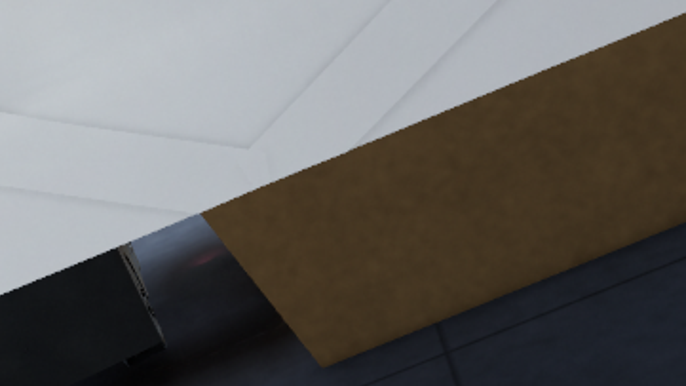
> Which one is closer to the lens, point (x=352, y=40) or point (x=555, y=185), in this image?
point (x=352, y=40)
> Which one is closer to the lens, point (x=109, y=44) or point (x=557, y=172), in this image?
point (x=109, y=44)
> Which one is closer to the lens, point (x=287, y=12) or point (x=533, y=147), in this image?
point (x=287, y=12)
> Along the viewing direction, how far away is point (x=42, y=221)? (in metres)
1.65 metres
